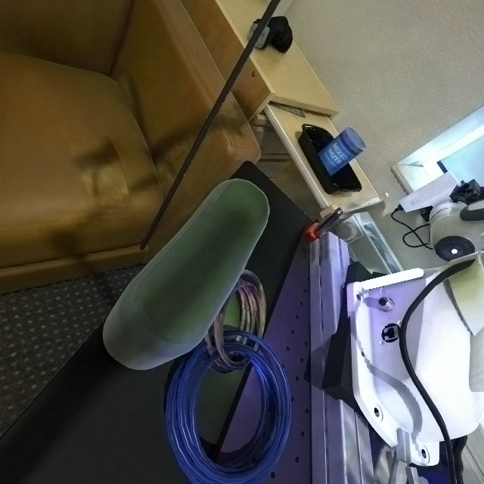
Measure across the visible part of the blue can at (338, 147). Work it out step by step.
True span: about 7.0 cm
Endpoints: (333, 140), (349, 161)
Apparent span = sqrt((349 - 333)^2 + (161 - 140)^2) = 26 px
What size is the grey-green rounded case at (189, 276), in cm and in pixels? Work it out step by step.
True span: about 18.4 cm
Endpoints: (126, 366), (255, 185)
Apparent span = sqrt((255 - 126)^2 + (366 - 185)^2) = 222 px
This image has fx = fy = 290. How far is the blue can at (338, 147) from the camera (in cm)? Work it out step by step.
Distance from the camera = focal length * true span / apparent span = 290 * 7.0 / 26 = 78.1 cm
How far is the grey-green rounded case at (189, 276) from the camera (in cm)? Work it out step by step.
Distance from the camera = focal length * true span / apparent span = 290 * 18.4 / 222 = 24.0 cm
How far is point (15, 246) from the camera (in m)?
0.583
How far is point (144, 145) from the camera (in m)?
0.800
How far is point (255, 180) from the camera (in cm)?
52.6
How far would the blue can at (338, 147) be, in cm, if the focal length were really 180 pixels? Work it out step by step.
Distance from the camera = focal length * true span / apparent span = 180 * 7.0 / 26 = 48.5 cm
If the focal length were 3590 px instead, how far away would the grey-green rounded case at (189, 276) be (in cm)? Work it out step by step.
Distance from the camera = focal length * true span / apparent span = 3590 * 18.4 / 222 = 297.5 cm
